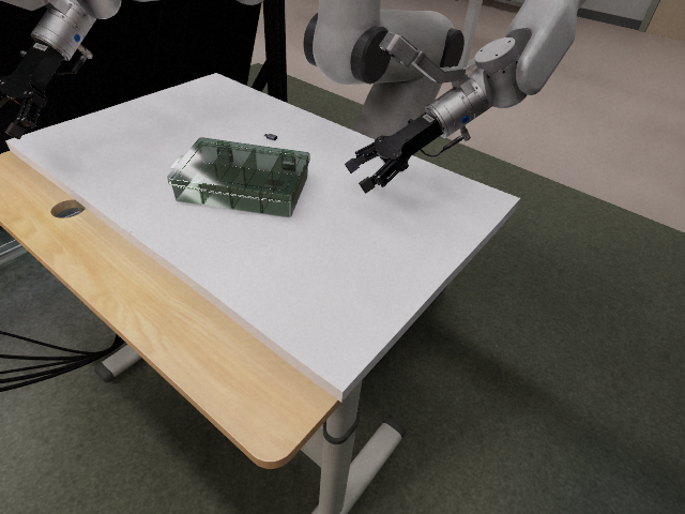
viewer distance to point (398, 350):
136 cm
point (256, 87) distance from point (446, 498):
180 cm
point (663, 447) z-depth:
118 cm
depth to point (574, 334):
145 cm
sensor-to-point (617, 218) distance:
195 cm
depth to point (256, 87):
205 cm
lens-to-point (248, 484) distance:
106 cm
